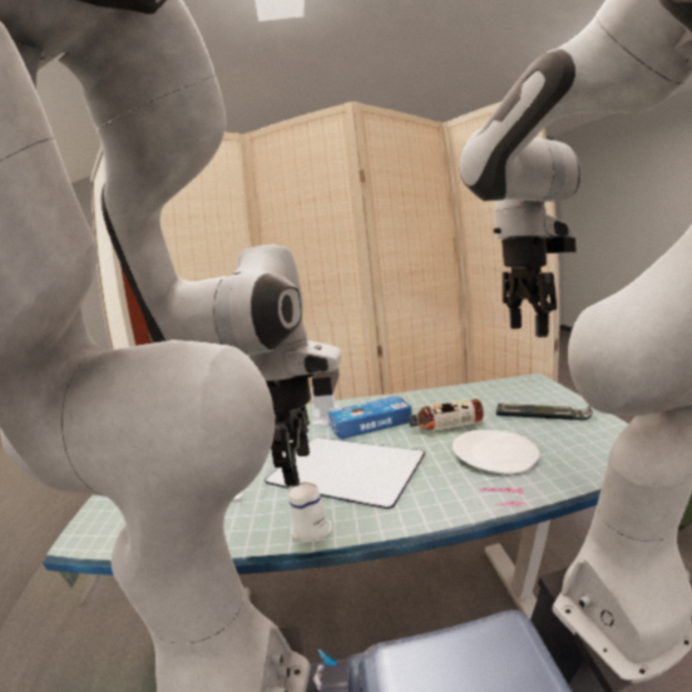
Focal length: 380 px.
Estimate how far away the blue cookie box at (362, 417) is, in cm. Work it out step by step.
Real size ≈ 21.8 cm
Edges: (329, 426), (411, 406)
Apparent size = √((411 - 329)² + (426 - 406)²) = 84 px
Distance from the camera = focal length · real size / apparent size = 380 · 21.8 / 84 = 98.6 cm
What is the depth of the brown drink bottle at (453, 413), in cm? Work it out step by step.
Real size ≈ 17.2 cm
Edges: (417, 420), (483, 409)
Apparent size = √((483 - 417)² + (420 - 409)²) = 67 px
Distance from the camera = focal length · real size / apparent size = 380 · 17.2 / 67 = 97.6 cm
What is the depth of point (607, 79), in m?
0.217
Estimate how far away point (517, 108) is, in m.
0.311
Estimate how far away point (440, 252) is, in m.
1.422
